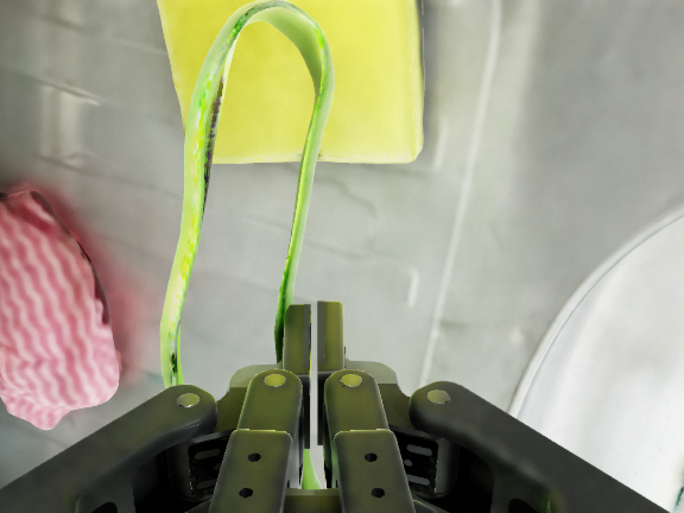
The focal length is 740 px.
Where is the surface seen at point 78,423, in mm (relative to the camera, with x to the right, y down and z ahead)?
(-133, 84, 368)

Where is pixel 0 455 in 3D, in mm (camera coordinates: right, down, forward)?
(-188, 109, 399)

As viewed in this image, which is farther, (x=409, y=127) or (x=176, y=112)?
(x=176, y=112)

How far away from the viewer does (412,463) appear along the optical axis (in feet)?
0.52

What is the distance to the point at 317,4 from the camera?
0.747ft

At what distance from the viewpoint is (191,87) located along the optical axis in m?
0.25

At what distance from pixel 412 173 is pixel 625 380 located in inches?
7.42

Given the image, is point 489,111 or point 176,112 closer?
point 489,111

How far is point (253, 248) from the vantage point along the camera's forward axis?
0.30 metres

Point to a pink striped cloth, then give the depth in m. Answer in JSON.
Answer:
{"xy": [33, 356], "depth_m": 0.306}

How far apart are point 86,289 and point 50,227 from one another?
0.103ft

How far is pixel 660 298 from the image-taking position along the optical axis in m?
0.36

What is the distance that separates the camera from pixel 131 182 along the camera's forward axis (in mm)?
306

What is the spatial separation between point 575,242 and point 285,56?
11.4 cm

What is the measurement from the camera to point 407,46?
0.22m

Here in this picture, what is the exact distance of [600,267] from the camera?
249 mm

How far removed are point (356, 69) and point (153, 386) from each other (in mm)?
187
